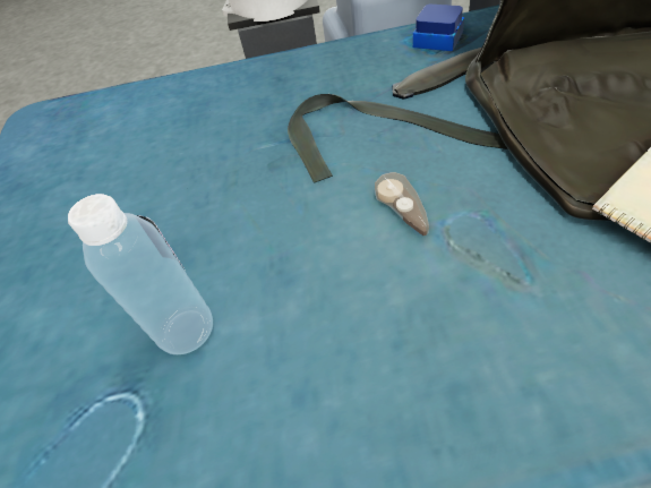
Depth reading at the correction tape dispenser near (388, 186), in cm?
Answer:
about 48.5 centimeters
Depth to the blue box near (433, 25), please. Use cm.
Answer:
about 66.0 centimeters
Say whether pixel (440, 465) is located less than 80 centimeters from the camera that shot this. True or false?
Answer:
true
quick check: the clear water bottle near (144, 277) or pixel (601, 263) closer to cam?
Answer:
the clear water bottle near (144, 277)
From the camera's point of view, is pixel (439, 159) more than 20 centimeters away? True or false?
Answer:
true
